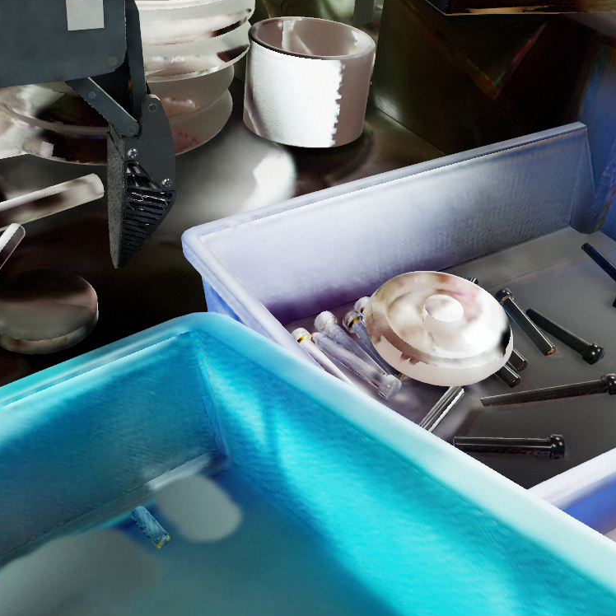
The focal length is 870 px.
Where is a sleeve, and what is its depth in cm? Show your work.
Location: (325, 100)
Endpoints: (296, 146), (314, 18)
Apparent size = sqrt((314 - 296)^2 + (146 - 18)^2) = 129 px
Real size ≈ 9.4 cm
Depth = focal length * real size / apparent size = 870 * 9.4 / 129 = 63.4 cm
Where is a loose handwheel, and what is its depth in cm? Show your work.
Location: (455, 340)
Endpoints: (364, 310), (512, 347)
Apparent size = sqrt((512 - 364)^2 + (347 - 310)^2) = 153 px
Real size ≈ 7.3 cm
Depth = focal length * real size / apparent size = 870 * 7.3 / 153 = 41.5 cm
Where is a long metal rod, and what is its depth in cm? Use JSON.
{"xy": [78, 194], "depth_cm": 52.4}
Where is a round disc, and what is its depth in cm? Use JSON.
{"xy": [64, 321], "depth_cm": 43.0}
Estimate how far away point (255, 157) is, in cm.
60.3
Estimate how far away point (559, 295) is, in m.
0.49
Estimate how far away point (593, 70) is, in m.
0.50
